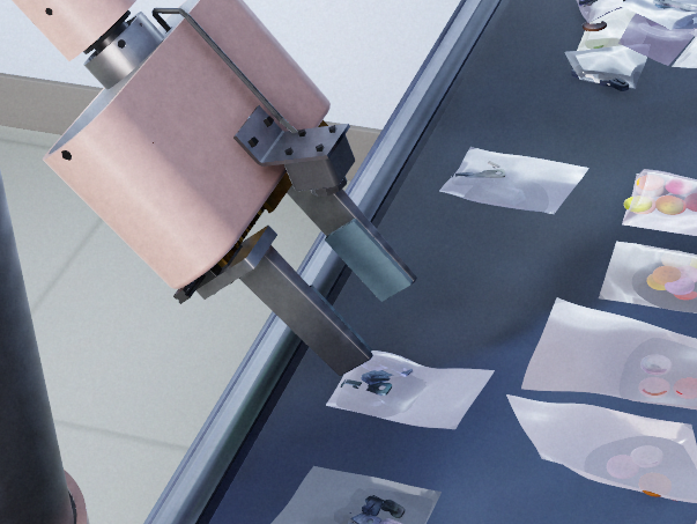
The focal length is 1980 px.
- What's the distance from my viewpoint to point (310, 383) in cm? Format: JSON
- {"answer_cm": 97.9}
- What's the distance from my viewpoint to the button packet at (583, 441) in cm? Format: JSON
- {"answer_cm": 92.2}
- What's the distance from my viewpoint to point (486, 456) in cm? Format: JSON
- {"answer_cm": 93.0}
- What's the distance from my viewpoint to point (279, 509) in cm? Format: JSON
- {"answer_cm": 91.1}
